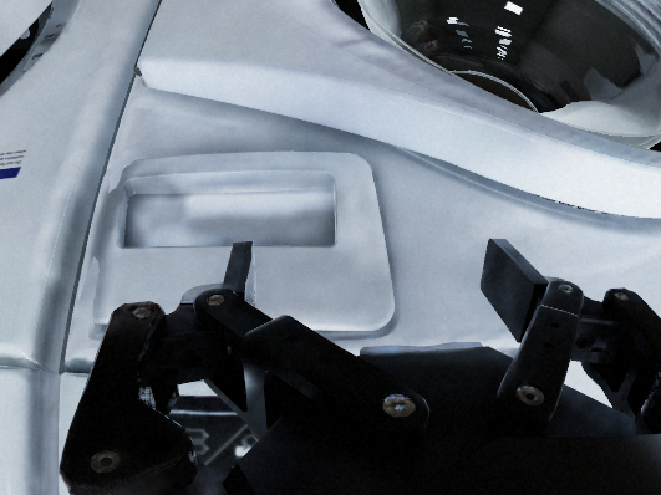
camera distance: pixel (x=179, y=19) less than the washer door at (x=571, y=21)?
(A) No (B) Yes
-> (B) Yes
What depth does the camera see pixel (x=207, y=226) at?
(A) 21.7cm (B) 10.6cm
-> (A) 21.7cm
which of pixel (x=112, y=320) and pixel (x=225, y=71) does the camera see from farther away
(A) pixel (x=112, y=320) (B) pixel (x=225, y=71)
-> (B) pixel (x=225, y=71)
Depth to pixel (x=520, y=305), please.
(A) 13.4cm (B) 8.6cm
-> (A) 13.4cm
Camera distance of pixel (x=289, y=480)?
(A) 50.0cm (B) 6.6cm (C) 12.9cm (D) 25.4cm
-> (B) 6.6cm
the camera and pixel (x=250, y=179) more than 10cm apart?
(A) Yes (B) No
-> (A) Yes
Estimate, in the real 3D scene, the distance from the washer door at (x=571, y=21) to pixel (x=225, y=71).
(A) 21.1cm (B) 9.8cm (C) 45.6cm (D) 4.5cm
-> (C) 45.6cm
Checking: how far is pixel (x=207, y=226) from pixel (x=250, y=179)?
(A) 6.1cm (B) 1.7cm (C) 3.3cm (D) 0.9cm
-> (C) 3.3cm
